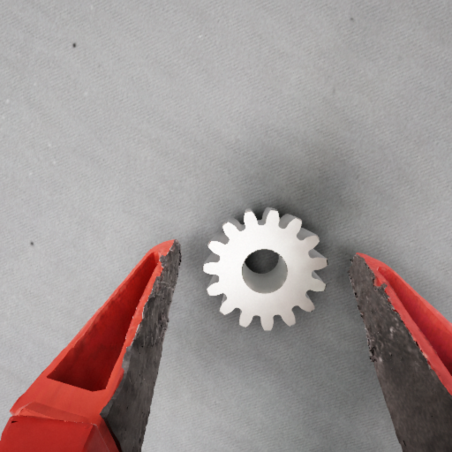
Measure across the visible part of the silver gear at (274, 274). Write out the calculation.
Actual size ≈ 4.0 cm
Endpoints: (214, 236), (309, 297)
Size in the image = √((309 - 214)² + (297 - 236)²) = 113 px
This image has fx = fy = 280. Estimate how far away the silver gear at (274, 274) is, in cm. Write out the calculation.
Distance = focal length × actual size / size in the image = 280 × 4.0 / 113 = 9.9 cm
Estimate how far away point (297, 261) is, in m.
0.093
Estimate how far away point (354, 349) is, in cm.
12.0
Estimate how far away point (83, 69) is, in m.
0.119
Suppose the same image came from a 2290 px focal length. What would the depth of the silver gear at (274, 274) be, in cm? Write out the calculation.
Distance = focal length × actual size / size in the image = 2290 × 4.0 / 113 = 81.1 cm
